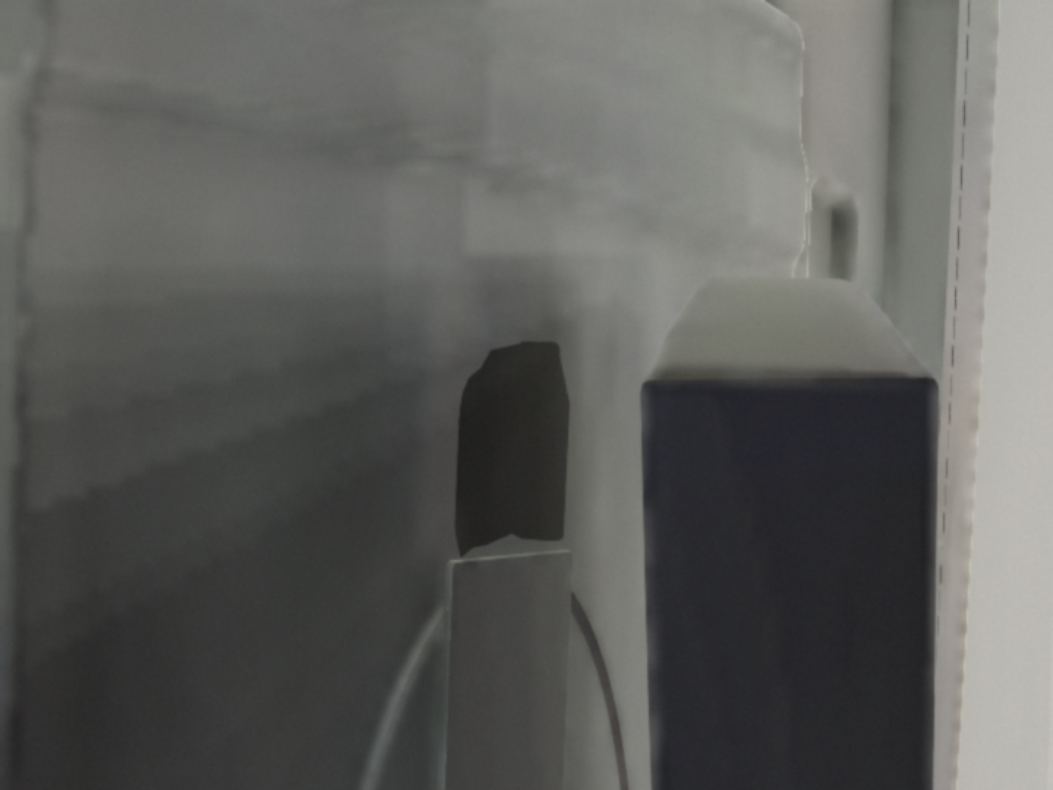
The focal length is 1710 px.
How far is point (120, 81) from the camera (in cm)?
14.2
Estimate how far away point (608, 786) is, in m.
0.224
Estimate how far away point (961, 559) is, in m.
0.313
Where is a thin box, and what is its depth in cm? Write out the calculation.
Location: (826, 579)
Edge pixels: (647, 701), (934, 701)
Size in the image = 934 - 647 = 287 px
True size ≈ 2.0 cm
Distance from the camera = focal length * true size / size in the image = 1710 * 2.0 / 287 = 11.9 cm
